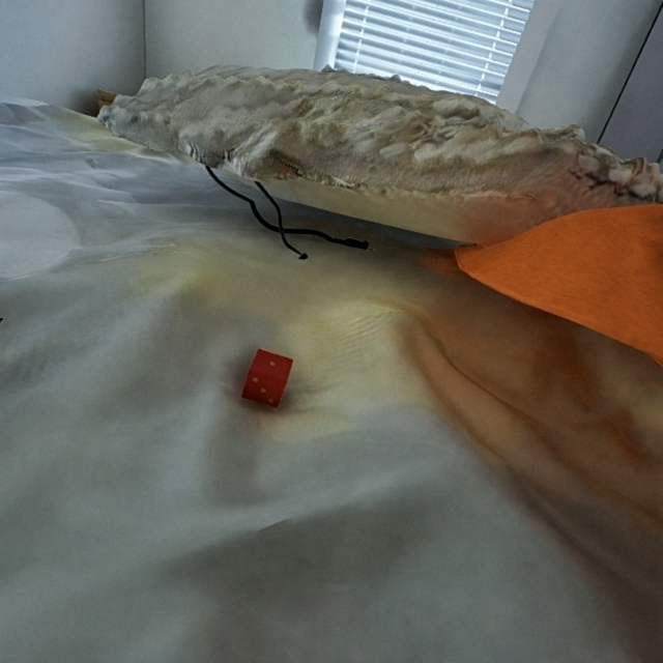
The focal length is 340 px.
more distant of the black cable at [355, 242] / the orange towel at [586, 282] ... the black cable
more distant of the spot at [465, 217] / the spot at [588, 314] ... the spot at [465, 217]
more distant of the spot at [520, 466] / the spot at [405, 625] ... the spot at [520, 466]
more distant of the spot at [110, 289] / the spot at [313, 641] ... the spot at [110, 289]
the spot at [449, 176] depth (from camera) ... 22.1 cm
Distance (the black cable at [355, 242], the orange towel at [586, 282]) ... 27.0 cm
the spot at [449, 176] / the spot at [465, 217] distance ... 3.5 cm
